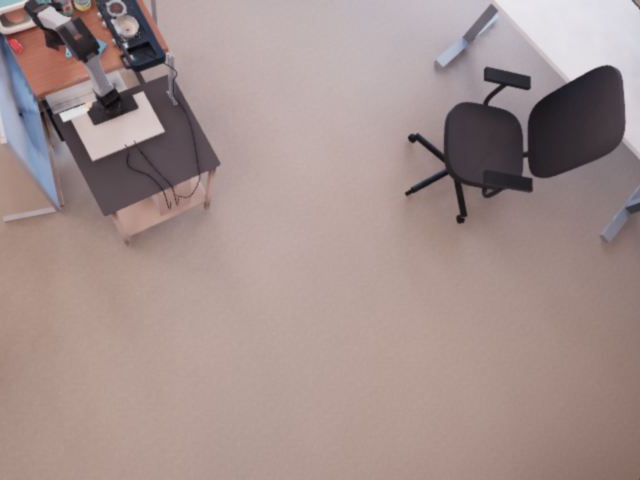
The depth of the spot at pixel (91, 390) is 2.63m.
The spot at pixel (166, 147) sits 2.27m from the camera.
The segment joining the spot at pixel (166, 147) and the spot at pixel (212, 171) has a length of 0.23m.
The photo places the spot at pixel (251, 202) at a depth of 3.05m.
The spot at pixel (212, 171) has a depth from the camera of 2.38m.
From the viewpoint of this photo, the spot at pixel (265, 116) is 3.19m away.
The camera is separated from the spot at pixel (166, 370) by 2.74m.
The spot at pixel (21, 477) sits 2.48m from the camera.
